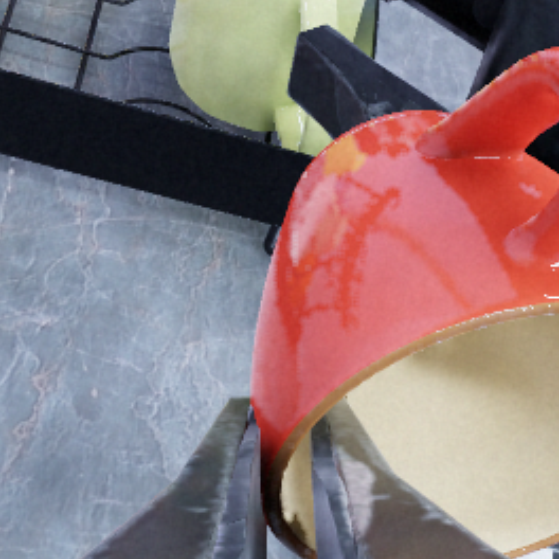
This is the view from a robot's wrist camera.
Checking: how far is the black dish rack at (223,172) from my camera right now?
About 42.0cm.
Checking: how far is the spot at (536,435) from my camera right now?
About 16.3cm.
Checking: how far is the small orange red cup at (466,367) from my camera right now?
About 17.3cm.
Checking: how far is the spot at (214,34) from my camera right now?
About 43.5cm.
